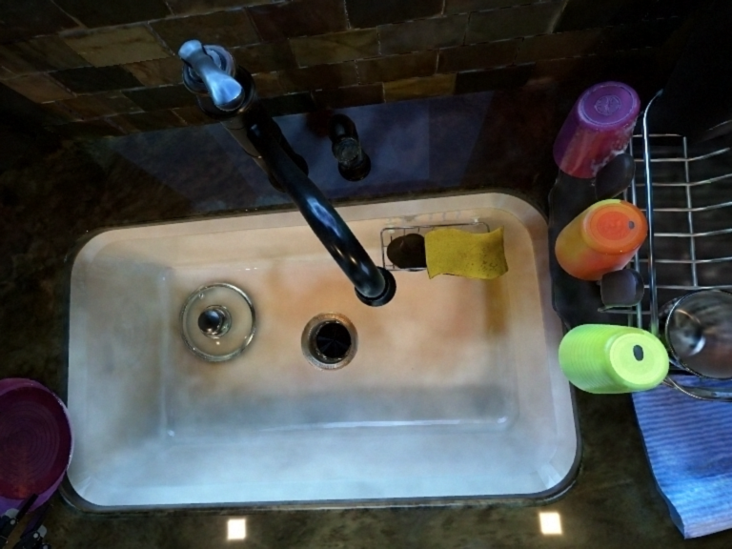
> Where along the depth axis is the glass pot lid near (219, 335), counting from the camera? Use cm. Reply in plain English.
Roughly 72.4 cm from the viewpoint.
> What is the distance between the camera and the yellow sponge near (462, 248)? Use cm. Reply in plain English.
56.4 cm, roughly.
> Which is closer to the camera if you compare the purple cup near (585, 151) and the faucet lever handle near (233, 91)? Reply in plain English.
The faucet lever handle is closer to the camera.
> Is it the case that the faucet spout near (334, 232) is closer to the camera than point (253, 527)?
yes
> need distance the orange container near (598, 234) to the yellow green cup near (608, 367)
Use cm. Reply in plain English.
About 12.5 cm.
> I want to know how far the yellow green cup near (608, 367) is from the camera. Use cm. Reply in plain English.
Close to 34.3 cm.
